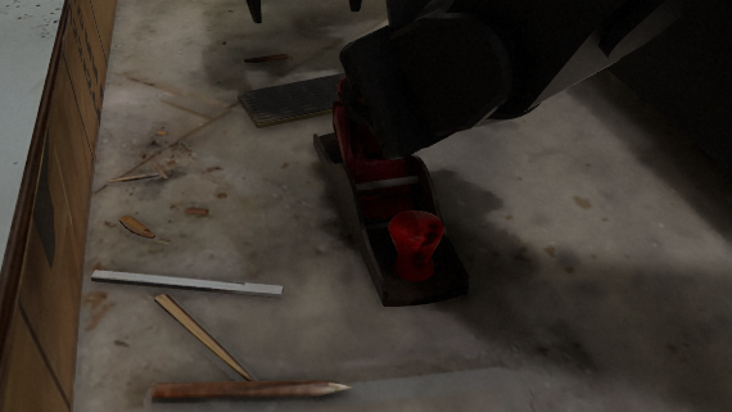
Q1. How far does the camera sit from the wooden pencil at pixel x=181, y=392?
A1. 449 mm

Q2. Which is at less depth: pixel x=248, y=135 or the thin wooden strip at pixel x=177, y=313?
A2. The thin wooden strip at pixel x=177, y=313

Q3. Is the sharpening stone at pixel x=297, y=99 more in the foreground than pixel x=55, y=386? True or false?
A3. False

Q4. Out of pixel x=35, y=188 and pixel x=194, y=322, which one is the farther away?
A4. Pixel x=194, y=322

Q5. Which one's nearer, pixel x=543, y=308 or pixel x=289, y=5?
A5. Pixel x=543, y=308

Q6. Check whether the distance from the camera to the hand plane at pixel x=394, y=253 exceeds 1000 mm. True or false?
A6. False

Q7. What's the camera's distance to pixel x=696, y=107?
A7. 573 mm

